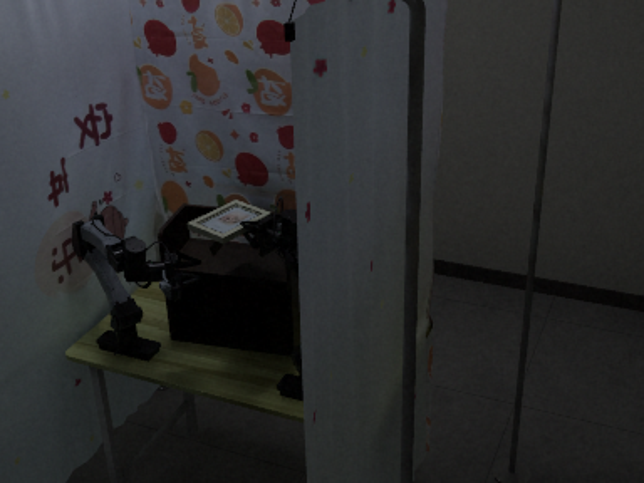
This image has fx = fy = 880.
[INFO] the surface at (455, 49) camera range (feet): 13
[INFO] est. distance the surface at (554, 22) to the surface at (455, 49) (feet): 5
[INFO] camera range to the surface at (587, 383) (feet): 12
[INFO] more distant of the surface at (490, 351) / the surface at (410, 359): surface at (490, 351)
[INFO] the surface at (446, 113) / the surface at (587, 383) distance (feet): 4
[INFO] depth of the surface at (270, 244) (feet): 8
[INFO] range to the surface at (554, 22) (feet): 8
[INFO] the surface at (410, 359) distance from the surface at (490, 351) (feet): 8
